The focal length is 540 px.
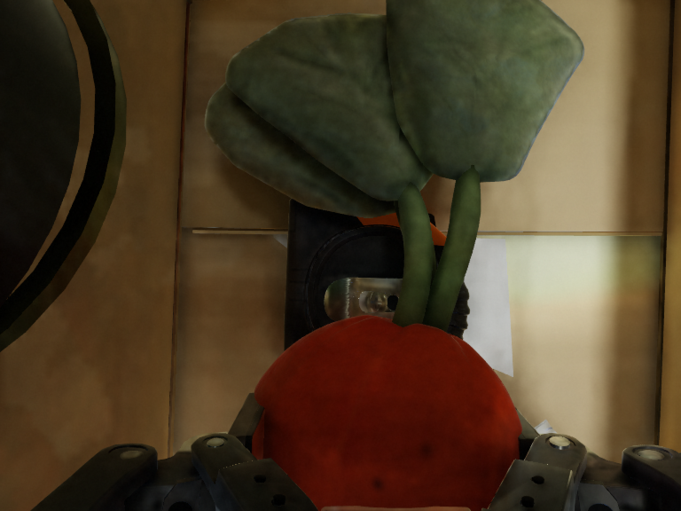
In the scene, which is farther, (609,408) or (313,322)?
(609,408)

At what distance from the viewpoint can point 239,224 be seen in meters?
0.229

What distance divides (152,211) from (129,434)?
0.271 ft

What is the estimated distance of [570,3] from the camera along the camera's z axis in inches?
8.70

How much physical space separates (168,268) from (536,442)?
6.21 inches

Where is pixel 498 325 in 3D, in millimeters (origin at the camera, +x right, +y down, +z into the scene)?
(67, 29, 226)

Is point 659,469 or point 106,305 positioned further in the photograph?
point 106,305

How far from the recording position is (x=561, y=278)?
225 millimetres

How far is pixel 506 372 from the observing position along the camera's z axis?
0.226 meters

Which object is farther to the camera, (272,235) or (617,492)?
(272,235)

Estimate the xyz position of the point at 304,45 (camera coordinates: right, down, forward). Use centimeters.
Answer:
(-1.2, -6.7, 17.2)

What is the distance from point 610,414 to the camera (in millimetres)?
223

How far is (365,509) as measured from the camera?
104mm

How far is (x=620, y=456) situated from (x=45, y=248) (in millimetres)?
227

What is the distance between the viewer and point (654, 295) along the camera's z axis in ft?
0.726

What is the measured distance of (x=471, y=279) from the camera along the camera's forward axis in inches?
8.96

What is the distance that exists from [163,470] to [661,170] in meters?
0.212

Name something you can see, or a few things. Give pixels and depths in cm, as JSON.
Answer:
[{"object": "plush radish", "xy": [392, 440], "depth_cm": 13.2}]
